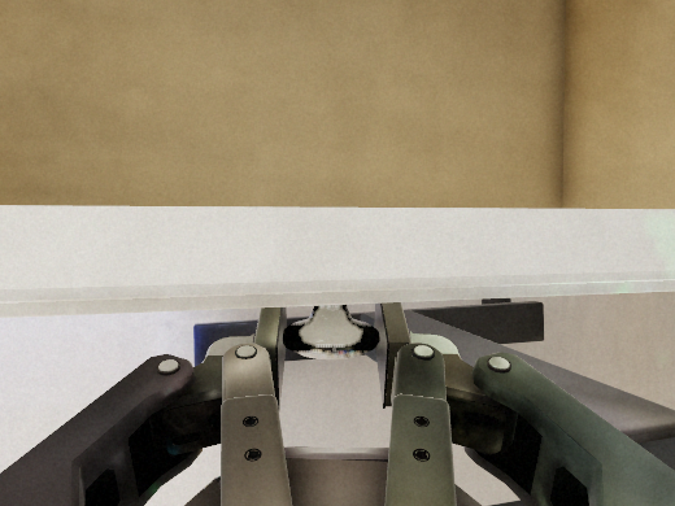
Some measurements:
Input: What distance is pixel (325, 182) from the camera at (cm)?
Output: 21.4 cm
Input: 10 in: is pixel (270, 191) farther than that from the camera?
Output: no
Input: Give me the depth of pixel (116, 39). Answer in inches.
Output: 7.4 in
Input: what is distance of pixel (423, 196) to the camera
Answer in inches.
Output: 8.9 in
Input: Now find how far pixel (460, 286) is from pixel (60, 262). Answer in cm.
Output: 7.1 cm
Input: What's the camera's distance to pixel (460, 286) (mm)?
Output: 102 mm
